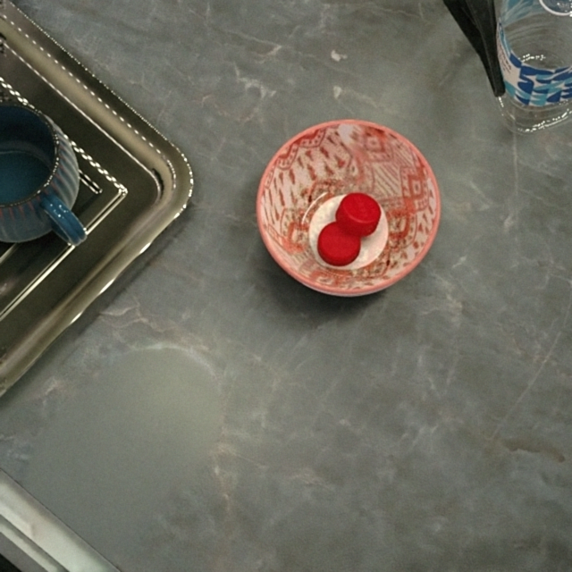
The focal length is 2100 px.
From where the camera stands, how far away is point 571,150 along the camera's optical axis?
138.1cm

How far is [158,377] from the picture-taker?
1.34m

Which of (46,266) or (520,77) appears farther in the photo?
(46,266)

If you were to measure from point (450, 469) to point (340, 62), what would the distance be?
0.29 meters

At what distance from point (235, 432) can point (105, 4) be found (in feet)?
1.02

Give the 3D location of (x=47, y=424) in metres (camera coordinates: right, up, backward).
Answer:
(-0.152, -0.088, -1.338)

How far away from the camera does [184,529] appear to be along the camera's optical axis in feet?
4.32

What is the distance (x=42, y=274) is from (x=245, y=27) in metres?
0.22

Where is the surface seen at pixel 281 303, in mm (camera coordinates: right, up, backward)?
(-3, -11, -1357)

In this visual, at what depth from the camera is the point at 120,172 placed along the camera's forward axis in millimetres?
1385

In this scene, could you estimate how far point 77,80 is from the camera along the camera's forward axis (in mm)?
1389

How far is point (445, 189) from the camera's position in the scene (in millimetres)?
1376

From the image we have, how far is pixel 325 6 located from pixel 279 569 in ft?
1.25

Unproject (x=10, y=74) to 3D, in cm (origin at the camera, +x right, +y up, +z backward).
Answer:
(-18.5, 14.2, -140.8)

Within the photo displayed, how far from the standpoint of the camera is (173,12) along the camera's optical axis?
4.654 feet

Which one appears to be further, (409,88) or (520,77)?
(409,88)

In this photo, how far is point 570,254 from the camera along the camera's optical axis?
136.0cm

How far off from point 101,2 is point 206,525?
366 millimetres

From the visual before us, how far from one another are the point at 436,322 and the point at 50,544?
0.930 feet

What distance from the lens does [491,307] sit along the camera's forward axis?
1.35 meters
